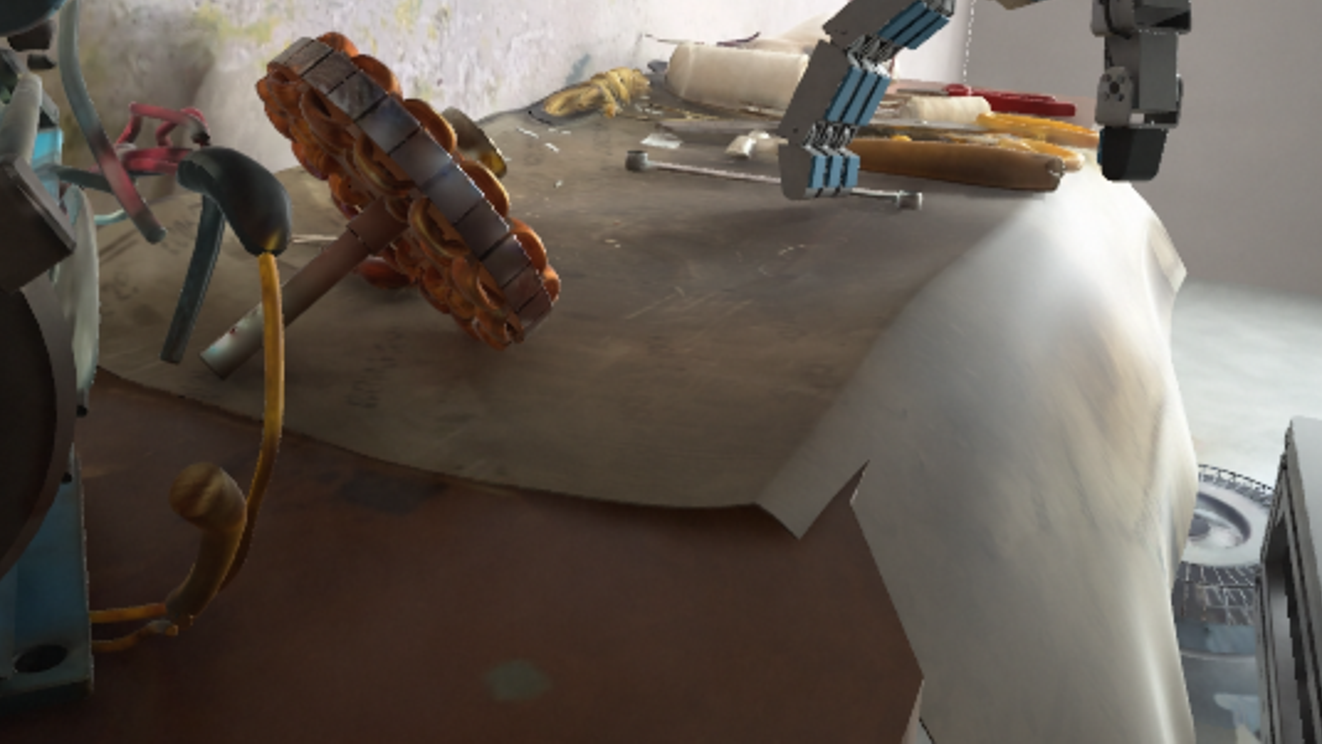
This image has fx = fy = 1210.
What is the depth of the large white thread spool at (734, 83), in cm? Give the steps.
Actual span ≈ 5.3 cm
Endpoints: (731, 113), (738, 49)
Span in pixels = √((738 - 731)² + (113 - 49)²) = 64 px
Depth = focal length × actual span / span in pixels = 1210 × 5.3 / 64 = 100.2 cm
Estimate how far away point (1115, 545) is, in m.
0.499
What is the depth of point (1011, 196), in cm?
80.1
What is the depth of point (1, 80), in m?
0.309
